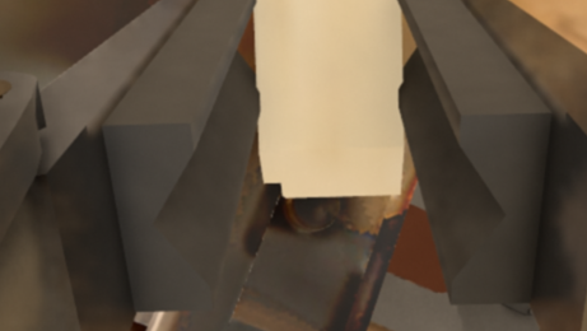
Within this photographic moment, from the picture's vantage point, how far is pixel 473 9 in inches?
3.58

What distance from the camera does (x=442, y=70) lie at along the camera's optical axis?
70mm

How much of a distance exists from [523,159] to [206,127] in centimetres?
4.2

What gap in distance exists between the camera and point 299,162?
0.394ft

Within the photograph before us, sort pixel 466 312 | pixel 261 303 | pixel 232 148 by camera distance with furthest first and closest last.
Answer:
1. pixel 466 312
2. pixel 261 303
3. pixel 232 148

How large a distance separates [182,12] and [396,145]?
0.136ft

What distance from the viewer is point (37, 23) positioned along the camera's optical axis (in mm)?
185

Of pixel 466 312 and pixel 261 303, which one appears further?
pixel 466 312

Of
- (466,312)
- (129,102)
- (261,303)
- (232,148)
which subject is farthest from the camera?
(466,312)

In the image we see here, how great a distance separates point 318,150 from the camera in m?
0.118

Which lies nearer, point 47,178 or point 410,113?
point 47,178

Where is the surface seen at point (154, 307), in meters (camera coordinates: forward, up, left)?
(0.068, -0.014, 0.013)

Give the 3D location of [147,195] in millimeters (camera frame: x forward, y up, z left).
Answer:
(63, -3, 13)

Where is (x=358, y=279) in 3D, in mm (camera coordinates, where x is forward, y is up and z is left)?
(185, -30, -17)

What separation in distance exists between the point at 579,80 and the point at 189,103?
3.5 centimetres

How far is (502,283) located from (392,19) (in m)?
0.060

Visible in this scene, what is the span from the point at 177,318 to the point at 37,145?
4.24 inches

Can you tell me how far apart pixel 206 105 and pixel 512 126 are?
2.8 cm

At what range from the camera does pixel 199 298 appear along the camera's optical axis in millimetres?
68

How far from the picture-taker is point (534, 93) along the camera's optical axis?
2.47 inches

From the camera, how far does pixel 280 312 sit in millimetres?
178

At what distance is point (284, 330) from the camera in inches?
7.00

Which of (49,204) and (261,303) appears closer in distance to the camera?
(49,204)
